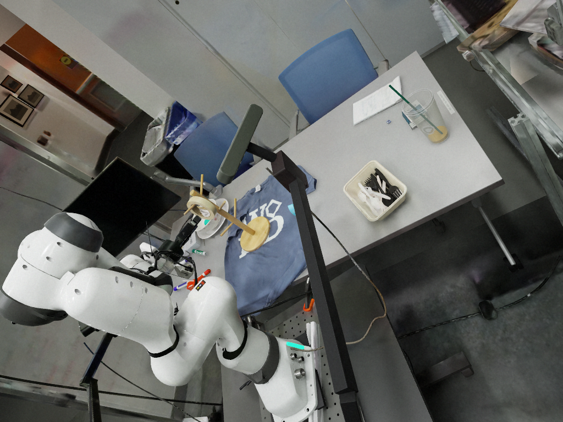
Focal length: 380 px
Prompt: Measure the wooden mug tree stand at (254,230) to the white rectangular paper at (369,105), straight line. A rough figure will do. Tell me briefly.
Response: Straight line: 0.7 metres.

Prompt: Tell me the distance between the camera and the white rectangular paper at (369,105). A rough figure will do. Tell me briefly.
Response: Approximately 1.5 metres.

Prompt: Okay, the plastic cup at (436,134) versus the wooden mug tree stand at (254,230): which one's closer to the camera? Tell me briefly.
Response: The plastic cup, by the look of it.

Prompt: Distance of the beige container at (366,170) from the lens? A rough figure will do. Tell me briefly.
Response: 1.3 metres.

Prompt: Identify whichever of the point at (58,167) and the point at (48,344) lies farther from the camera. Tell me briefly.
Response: The point at (58,167) is the farther one.

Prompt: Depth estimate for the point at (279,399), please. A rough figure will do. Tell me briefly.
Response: Close to 0.9 metres.

